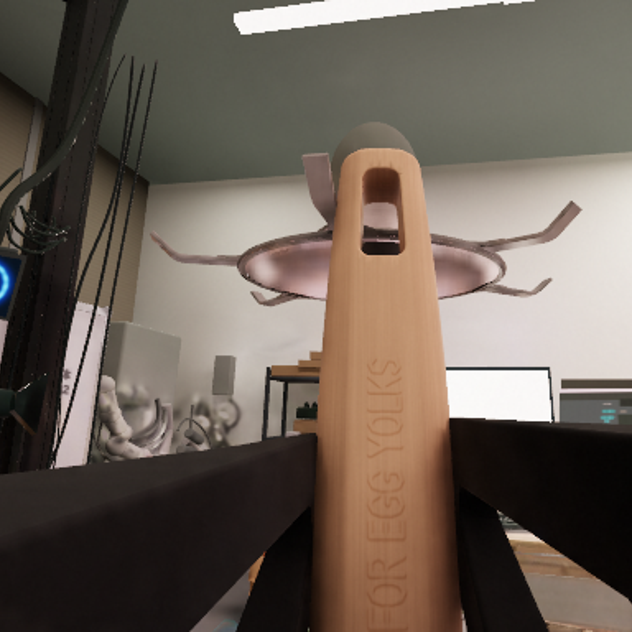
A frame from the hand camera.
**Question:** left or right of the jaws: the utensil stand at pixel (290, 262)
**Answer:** left

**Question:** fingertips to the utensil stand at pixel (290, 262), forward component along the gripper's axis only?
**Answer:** 3.1 in

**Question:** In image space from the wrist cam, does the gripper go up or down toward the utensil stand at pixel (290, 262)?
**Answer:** up

